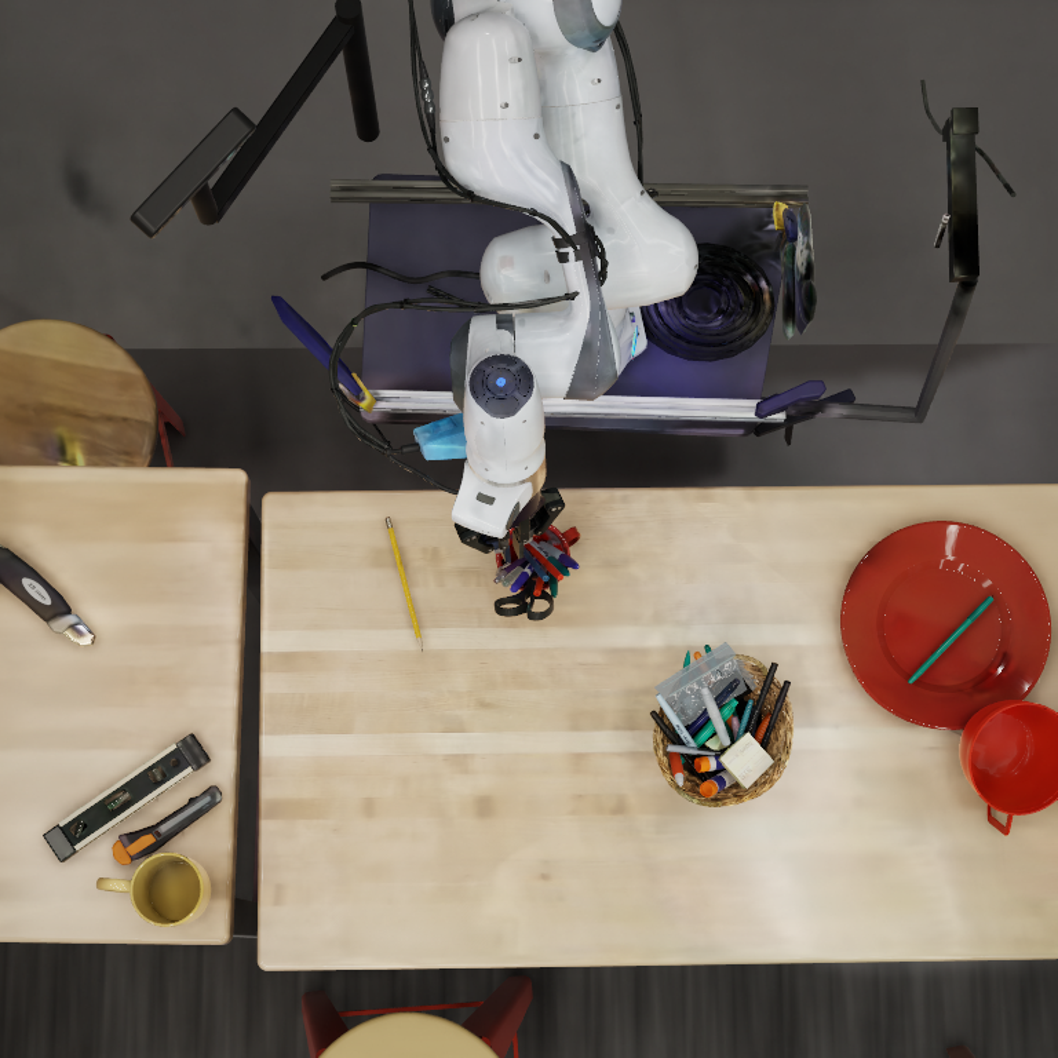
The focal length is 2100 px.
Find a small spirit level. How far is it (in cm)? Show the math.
Location: (76, 842)
Endpoints: (51, 849), (202, 745)
Size in pixels = √((202 - 51)² + (849 - 745)²) = 183 px
Actual size ≈ 22.0 cm
Depth = focal length · actual size / size in pixels = 2100 · 22.0 / 183 = 252.5 cm
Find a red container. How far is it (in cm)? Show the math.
Location: (1017, 733)
Endpoints: (1008, 699), (1008, 833)
Size in pixels = 833 - 699 = 134 px
Actual size ≈ 16.4 cm
Depth = focal length · actual size / size in pixels = 2100 · 16.4 / 134 = 257.0 cm
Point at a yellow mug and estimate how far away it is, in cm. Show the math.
Location: (166, 876)
Endpoints: (143, 861), (171, 927)
Size in pixels = √((171 - 143)² + (927 - 861)²) = 72 px
Actual size ≈ 8.4 cm
Depth = focal length · actual size / size in pixels = 2100 · 8.4 / 72 = 245.0 cm
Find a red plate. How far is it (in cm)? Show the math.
Location: (898, 606)
Endpoints: (851, 669), (1037, 576)
Size in pixels = √((1037 - 851)² + (669 - 576)²) = 208 px
Actual size ≈ 26.5 cm
Depth = focal length · actual size / size in pixels = 2100 · 26.5 / 208 = 267.5 cm
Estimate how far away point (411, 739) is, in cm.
261.2
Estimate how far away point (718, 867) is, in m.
2.587
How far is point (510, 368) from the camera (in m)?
2.209
